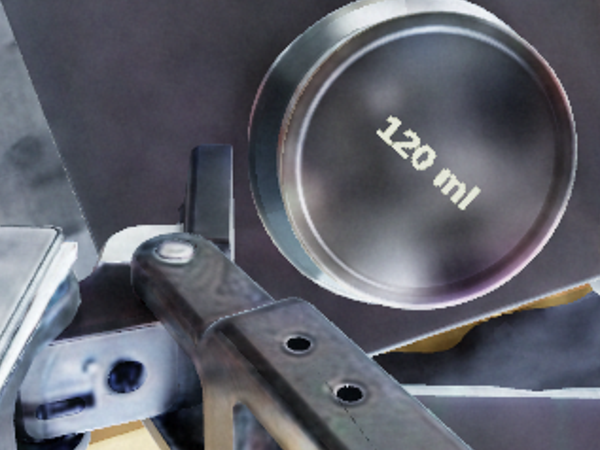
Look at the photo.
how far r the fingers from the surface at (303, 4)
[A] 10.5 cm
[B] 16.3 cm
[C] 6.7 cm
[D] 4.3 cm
[C] 6.7 cm
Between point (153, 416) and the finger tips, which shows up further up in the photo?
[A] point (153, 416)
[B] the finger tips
[B] the finger tips
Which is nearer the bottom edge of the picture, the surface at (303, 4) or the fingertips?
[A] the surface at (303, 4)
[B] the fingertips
[B] the fingertips
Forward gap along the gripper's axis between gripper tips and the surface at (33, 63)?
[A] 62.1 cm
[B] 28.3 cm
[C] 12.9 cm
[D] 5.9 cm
[D] 5.9 cm
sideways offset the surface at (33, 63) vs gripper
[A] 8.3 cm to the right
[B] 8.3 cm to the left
[B] 8.3 cm to the left
